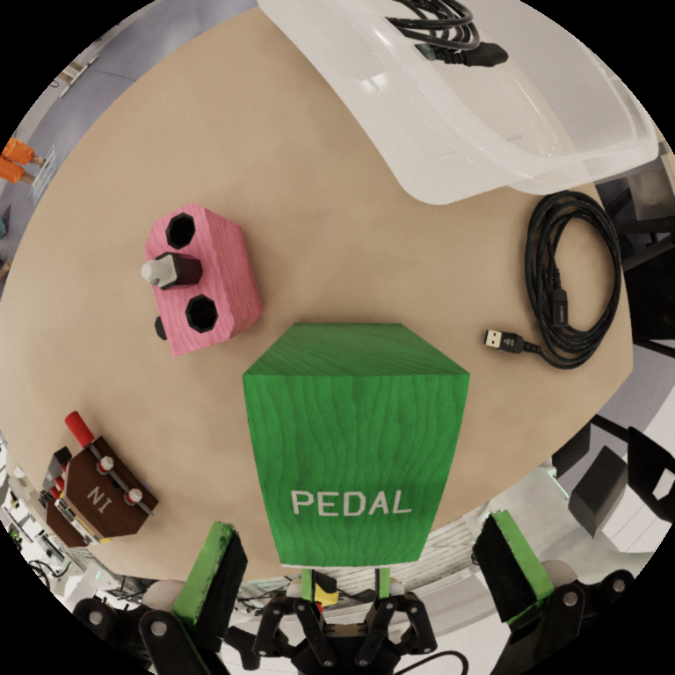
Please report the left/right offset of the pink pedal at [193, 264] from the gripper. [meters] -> From here, 0.078 m to the left.
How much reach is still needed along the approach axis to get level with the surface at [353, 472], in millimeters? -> 8 mm ahead.
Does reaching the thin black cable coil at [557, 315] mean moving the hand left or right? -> Right, no doubt.
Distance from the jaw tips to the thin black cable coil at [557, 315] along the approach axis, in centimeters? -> The thin black cable coil at [557, 315] is 9.6 cm ahead.
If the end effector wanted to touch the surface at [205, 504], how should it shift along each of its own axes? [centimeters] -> The hand-frame displacement from the fingertips to the surface at [205, 504] is 15.2 cm to the left, 13.7 cm down and 11.1 cm forward.
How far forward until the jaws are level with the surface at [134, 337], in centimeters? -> The surface at [134, 337] is 11.1 cm ahead.
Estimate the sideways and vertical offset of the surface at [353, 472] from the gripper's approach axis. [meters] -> To center the surface at [353, 472] on the tool axis, the gripper moves 0.004 m to the left and 0.020 m up.
